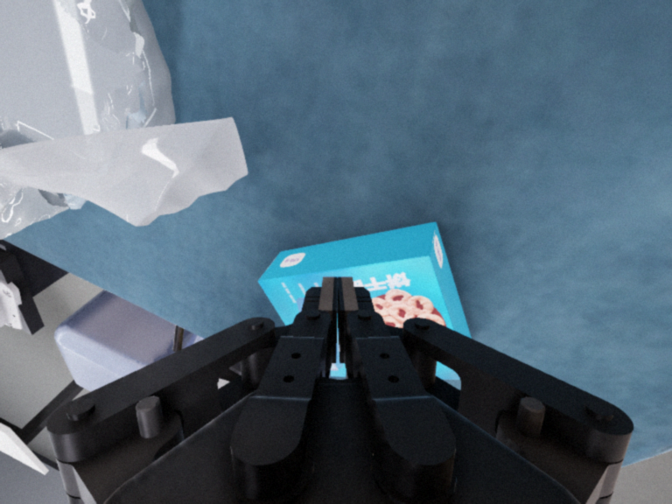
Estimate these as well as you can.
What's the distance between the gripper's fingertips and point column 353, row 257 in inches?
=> ~4.6 inches
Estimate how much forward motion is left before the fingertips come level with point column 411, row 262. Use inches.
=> ~3.3 inches
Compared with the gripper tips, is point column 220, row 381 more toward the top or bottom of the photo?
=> bottom
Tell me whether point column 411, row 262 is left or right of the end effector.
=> right
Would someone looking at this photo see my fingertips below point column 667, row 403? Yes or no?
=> no
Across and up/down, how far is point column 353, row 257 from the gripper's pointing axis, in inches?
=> right: 0.5 inches, then down: 0.6 inches
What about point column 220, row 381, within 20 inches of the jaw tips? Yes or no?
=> yes
